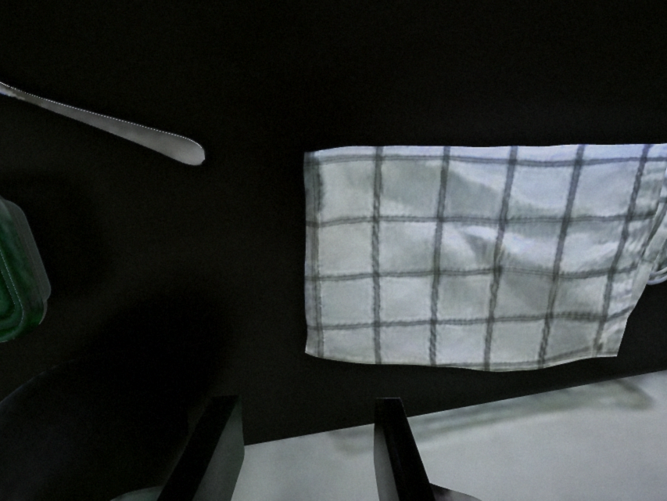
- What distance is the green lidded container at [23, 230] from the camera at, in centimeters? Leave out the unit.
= 19.1
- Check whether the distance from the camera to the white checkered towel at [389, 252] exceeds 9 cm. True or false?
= True.
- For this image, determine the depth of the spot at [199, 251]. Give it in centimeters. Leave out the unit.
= 21.0
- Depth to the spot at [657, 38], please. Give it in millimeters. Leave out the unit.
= 183
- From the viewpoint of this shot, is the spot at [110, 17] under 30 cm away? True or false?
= True.
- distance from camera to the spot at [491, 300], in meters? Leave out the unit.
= 0.221
